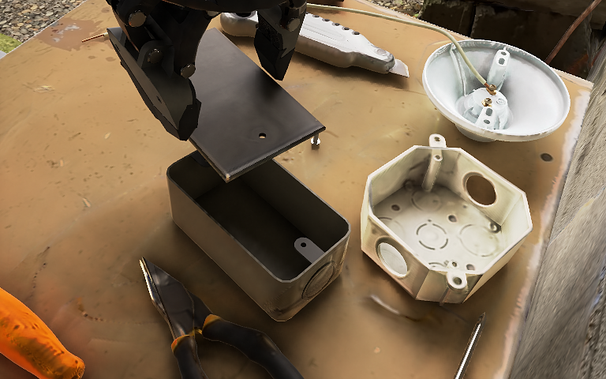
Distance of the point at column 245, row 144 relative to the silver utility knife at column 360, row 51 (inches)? 8.0
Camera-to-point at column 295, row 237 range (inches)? 14.6
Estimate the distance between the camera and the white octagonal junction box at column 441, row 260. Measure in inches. 14.6
